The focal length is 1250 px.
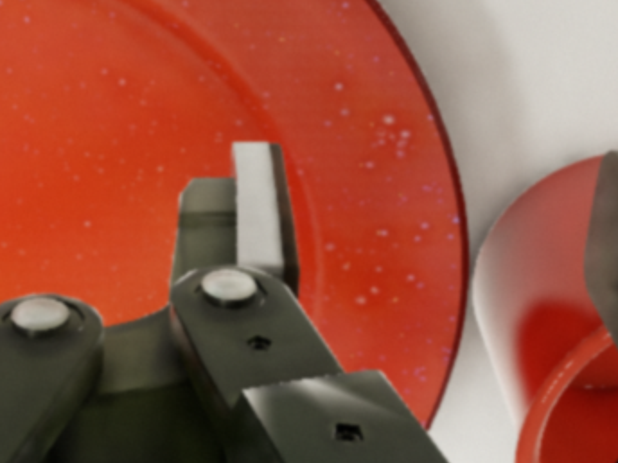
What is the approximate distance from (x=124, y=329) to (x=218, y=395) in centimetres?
2.1

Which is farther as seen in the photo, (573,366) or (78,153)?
(78,153)

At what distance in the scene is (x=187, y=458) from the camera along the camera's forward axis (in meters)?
0.123

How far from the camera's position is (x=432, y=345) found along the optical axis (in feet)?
1.088

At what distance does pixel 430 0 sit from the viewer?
1.053ft

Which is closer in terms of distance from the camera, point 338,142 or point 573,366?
point 573,366

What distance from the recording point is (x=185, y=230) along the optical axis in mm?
145

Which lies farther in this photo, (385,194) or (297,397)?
(385,194)

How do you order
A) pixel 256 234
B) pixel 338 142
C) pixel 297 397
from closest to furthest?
1. pixel 297 397
2. pixel 256 234
3. pixel 338 142

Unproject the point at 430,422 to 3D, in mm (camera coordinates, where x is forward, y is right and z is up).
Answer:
(342, 32, -51)

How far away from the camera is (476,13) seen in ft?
1.062

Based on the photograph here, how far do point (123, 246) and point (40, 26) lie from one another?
64mm

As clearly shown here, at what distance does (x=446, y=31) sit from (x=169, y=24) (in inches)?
2.94

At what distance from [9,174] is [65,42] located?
4.0cm

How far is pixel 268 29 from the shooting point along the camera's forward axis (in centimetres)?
29.2

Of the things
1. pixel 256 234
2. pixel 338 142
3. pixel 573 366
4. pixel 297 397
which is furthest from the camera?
pixel 338 142

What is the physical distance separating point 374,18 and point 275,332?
0.180 metres

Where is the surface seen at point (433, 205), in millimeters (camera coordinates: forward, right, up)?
(313, 31, 7)

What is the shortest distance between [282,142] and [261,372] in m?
0.202

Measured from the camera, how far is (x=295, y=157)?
312 millimetres

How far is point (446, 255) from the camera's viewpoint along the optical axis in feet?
1.047

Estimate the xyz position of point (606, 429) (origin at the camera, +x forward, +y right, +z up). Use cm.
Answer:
(36.4, 8.4, -5.6)

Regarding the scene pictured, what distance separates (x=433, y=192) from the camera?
0.311 m
